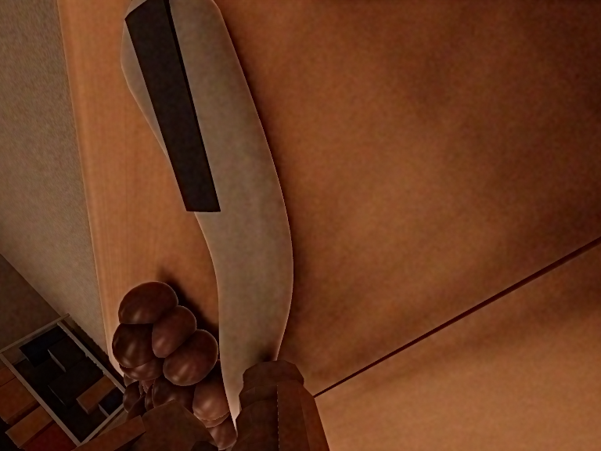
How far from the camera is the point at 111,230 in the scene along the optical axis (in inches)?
4.48

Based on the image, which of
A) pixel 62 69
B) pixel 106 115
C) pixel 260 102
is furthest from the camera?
pixel 62 69

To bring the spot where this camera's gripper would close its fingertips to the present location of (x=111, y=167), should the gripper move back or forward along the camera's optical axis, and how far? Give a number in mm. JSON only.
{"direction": "forward", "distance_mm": 21}

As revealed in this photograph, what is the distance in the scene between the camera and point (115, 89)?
0.07 metres

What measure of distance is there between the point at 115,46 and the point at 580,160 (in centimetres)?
11.1

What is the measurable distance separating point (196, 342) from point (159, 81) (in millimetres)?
97

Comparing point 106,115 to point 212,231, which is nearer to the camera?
point 212,231

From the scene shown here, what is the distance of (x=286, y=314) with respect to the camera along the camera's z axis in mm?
62

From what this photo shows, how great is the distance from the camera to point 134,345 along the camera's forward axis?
0.284 ft

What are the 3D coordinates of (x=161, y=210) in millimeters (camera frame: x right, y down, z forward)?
(-56, -6, 87)

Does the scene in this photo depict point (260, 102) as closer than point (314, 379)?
Yes

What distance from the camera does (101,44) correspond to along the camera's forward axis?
67 mm

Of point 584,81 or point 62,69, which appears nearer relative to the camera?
point 584,81

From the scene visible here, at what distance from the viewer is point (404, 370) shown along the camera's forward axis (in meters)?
0.06

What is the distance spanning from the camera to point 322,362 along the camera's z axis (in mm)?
79

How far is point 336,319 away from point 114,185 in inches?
4.23

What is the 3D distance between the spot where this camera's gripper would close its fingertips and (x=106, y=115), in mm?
108

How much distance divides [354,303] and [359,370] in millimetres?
30

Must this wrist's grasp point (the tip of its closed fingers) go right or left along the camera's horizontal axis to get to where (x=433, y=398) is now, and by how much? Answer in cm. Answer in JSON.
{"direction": "right", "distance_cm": 6.0}

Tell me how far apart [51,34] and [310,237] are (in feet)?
4.30

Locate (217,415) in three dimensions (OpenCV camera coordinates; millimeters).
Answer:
(-36, 83, 94)

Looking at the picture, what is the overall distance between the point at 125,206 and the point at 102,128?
0.106 ft

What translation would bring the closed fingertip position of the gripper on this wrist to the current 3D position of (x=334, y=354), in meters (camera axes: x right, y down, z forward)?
(0.033, -0.011, 0.005)

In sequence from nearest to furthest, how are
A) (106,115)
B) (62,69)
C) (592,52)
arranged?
(592,52), (106,115), (62,69)

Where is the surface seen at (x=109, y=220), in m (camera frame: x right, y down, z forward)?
(-0.098, -0.003, 0.111)

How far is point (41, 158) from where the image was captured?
1197 mm

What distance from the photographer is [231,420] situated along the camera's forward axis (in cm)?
10.9
